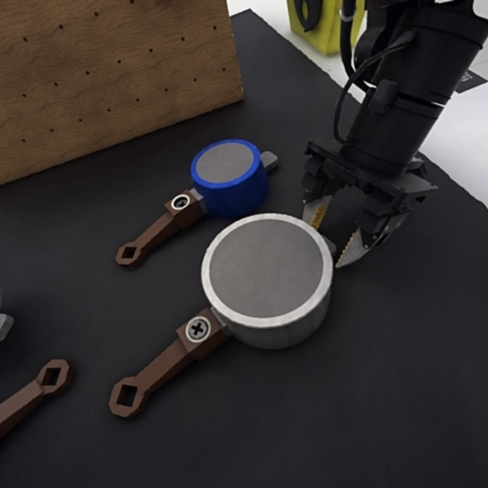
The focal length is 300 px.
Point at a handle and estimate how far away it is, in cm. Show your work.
Pixel: (168, 366)
Endpoints: (111, 409), (217, 321)
Size in pixels = sqrt((217 - 111)^2 + (409 - 321)^2) = 138 px
Physical size: about 12.6 cm
Distance = focal length * physical size / size in pixels = 300 * 12.6 / 138 = 27.4 cm
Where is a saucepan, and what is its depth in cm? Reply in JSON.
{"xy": [274, 280], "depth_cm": 25.7}
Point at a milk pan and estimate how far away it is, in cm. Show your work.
Pixel: (222, 185)
Endpoints: (190, 165), (268, 191)
Size in pixels = sqrt((268 - 190)^2 + (191 - 165)^2) = 82 px
Physical size: about 10.5 cm
Distance = focal length * physical size / size in pixels = 300 * 10.5 / 82 = 38.4 cm
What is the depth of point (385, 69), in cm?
21.8
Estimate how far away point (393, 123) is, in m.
0.222
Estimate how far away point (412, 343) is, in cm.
26.3
